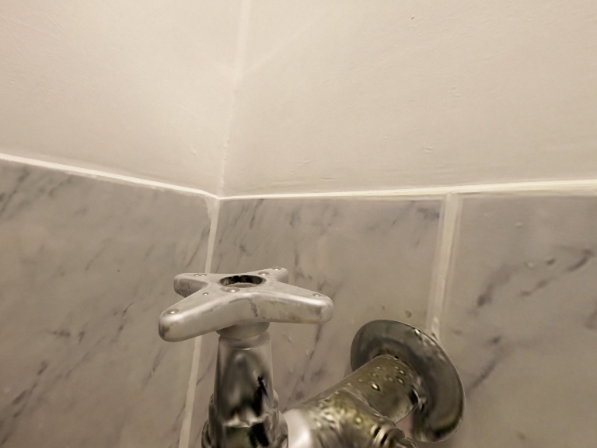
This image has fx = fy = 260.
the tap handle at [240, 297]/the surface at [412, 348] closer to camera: The tap handle at [240, 297]
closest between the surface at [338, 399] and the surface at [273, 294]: The surface at [273, 294]
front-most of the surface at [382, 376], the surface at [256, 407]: The surface at [256, 407]
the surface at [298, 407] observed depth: 0.10 m
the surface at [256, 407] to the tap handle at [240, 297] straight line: 0.03 m
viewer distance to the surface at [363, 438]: 0.09 m
